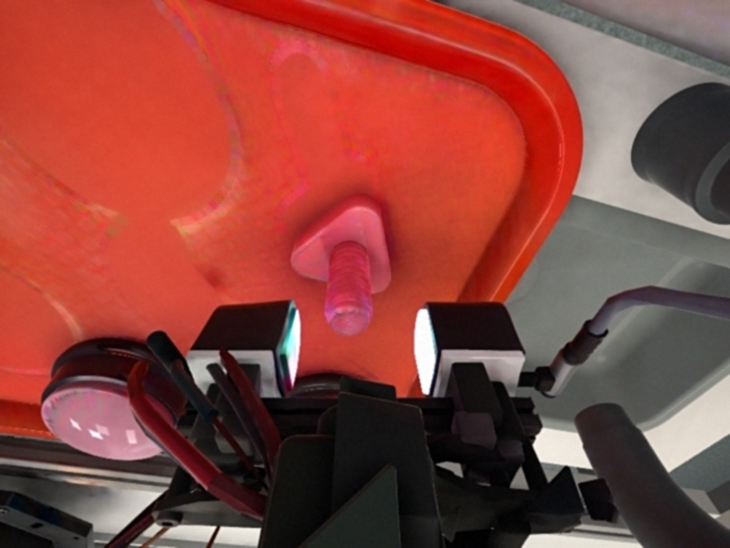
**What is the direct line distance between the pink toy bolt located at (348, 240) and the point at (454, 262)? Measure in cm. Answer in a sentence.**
The straight-line distance between the pink toy bolt located at (348, 240) and the point at (454, 262) is 6.1 cm.

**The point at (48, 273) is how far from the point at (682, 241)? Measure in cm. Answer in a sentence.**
distance from the point at (682, 241) to the point at (48, 273) is roughly 32.8 cm

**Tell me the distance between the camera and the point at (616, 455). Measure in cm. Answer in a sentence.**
The point at (616, 455) appears at a camera distance of 15.2 cm.

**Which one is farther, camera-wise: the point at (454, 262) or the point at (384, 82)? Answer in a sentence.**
Checking the point at (454, 262) against the point at (384, 82), the farther from the camera turns out to be the point at (454, 262).

